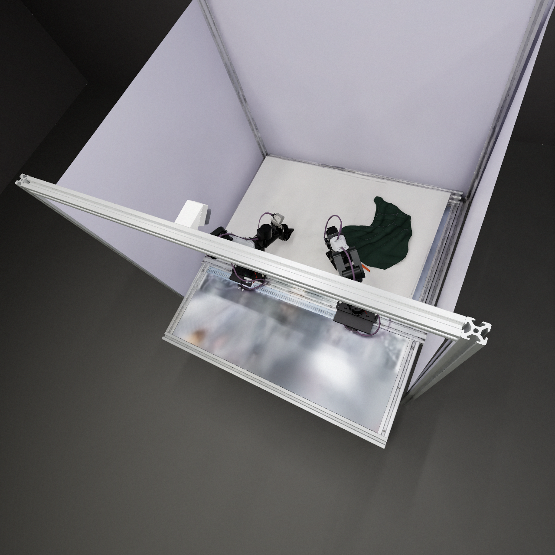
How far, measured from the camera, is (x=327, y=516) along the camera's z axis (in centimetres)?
202.5

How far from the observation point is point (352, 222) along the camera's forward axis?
1.879 metres

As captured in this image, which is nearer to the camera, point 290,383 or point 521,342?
point 290,383

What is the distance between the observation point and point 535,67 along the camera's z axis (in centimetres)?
216.6

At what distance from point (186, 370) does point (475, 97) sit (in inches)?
92.85

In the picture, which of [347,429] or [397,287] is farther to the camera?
[397,287]

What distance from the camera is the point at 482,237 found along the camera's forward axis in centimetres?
243.7

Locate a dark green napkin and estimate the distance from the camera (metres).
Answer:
(384, 239), 1.789 metres

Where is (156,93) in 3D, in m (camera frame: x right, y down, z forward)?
(-0.487, -0.741, 1.407)

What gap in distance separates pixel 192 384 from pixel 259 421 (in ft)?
1.889

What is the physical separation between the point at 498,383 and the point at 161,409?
2.224 metres

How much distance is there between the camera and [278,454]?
2.221 m

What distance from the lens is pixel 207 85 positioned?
1640 mm

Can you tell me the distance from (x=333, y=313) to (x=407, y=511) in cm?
122.7

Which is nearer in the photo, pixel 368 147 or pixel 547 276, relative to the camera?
pixel 368 147

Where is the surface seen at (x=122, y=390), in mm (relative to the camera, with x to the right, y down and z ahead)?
(-1185, 860, 2678)

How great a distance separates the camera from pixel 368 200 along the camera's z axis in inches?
75.04

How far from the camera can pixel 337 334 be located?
1.663m
